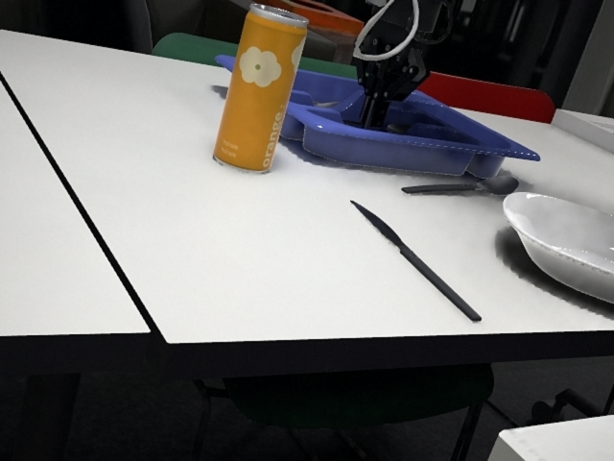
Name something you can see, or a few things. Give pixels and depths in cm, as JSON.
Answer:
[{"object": "white bowl", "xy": [560, 236], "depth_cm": 81.4}, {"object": "black handled knife", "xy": [456, 302], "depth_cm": 59.8}, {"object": "spoon", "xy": [499, 189], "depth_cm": 95.2}, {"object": "white book", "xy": [586, 123], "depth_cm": 150.9}, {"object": "orange drink can", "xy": [280, 33], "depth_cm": 71.0}]

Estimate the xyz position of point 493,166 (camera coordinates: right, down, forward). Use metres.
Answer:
(0.229, -0.078, 0.988)

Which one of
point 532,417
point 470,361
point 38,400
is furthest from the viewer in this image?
point 532,417

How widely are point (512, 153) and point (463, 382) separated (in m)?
0.359

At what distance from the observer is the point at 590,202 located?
3.431 feet

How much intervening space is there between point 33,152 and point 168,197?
0.118 meters

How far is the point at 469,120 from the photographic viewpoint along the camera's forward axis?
3.618 feet

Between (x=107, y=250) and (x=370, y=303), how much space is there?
183 millimetres

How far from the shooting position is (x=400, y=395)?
1092 millimetres

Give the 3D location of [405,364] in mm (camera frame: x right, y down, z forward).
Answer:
(66, 90, 540)

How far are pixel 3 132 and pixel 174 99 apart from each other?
0.955 feet

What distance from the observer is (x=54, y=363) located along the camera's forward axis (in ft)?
1.383

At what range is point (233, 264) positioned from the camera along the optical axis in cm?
55.8

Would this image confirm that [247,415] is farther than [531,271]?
Yes

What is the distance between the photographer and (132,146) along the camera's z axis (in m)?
0.738

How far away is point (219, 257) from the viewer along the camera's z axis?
22.12 inches

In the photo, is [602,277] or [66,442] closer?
[602,277]

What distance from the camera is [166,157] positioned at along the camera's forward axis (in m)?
0.733
